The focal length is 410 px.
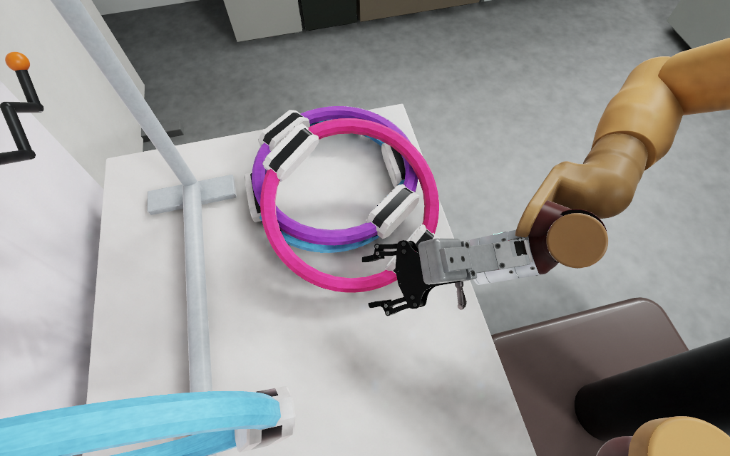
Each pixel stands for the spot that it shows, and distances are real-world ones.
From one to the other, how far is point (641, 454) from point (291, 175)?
2.092 ft

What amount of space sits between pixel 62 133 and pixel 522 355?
54.50 inches

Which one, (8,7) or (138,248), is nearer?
(138,248)

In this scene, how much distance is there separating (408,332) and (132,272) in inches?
17.86

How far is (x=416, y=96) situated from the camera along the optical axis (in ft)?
6.01

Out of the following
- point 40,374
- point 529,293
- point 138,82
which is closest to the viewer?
point 40,374

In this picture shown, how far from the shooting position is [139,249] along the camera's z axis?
27.03 inches

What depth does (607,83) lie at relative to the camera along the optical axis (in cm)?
185.5

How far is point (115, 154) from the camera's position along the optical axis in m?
1.43

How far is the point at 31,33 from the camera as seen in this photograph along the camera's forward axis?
110.3 cm

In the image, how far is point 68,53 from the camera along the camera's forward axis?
126.7 centimetres

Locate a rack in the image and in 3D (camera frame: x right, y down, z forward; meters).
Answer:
(187, 197), at (-0.293, -0.051, 0.677)

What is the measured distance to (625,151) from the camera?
0.49m

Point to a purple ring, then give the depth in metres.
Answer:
[403,197], 0.647 metres

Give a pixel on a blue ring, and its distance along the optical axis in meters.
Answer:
(219, 412), 0.251 meters

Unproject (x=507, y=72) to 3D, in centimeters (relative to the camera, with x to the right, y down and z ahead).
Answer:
(65.6, -71.8, 189.6)

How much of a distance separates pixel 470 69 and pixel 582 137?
58.1cm

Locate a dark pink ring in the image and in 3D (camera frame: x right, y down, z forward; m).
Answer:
(289, 148), at (-0.116, -0.123, 0.634)

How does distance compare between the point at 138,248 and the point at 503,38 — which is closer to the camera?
the point at 138,248

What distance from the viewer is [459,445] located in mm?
543

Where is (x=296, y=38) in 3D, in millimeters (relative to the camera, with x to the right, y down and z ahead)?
(-339, -933, 2028)
